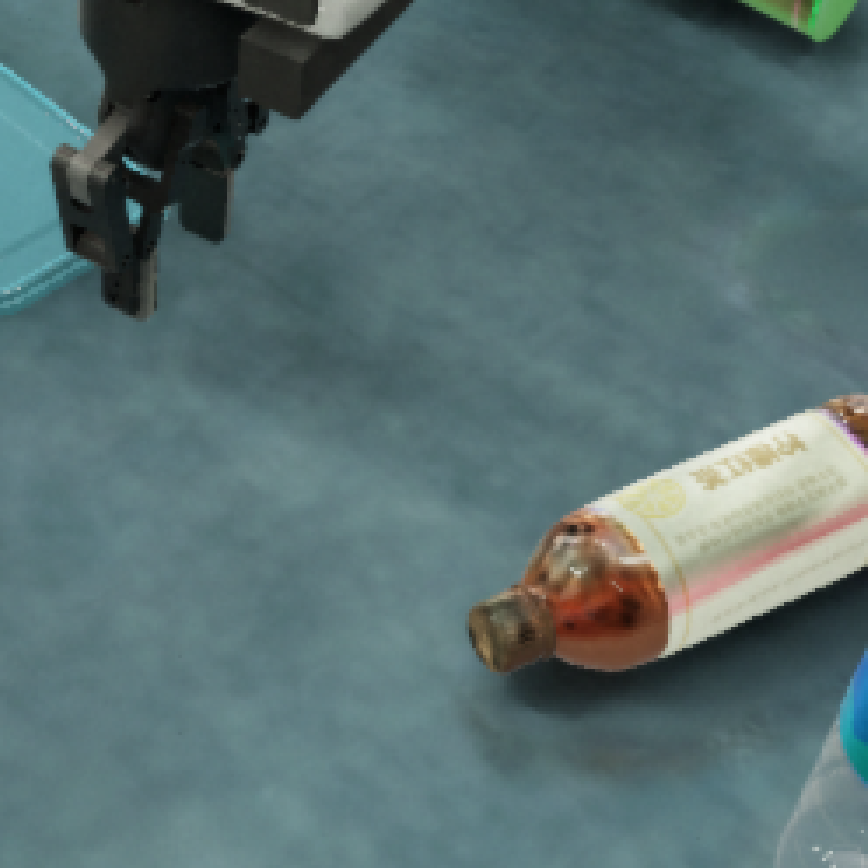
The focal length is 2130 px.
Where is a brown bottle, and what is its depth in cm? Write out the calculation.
Pixel: (733, 512)
Edges: (698, 458), (766, 608)
Size in the image = √((766 - 698)² + (608 - 458)²) = 165 px
Actual size ≈ 6.3 cm
Distance from the camera = focal length · actual size / size in the image = 2130 · 6.3 / 165 = 81.3 cm
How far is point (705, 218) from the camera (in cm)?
100.5
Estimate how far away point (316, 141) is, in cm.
101.7
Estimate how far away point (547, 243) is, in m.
0.984
